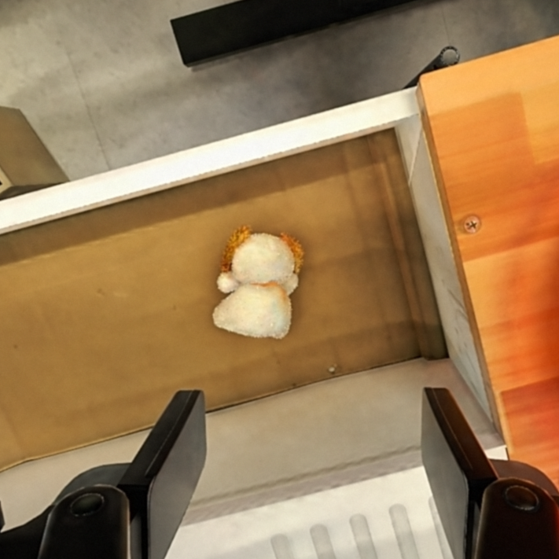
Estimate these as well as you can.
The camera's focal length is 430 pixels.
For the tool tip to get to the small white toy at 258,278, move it 35 millimeters left, 10 millimeters up and 114 millimeters forward.
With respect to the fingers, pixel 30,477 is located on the left.
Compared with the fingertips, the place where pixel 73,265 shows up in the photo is higher.
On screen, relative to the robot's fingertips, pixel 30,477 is lower.
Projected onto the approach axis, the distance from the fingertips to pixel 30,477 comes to 131 millimeters.
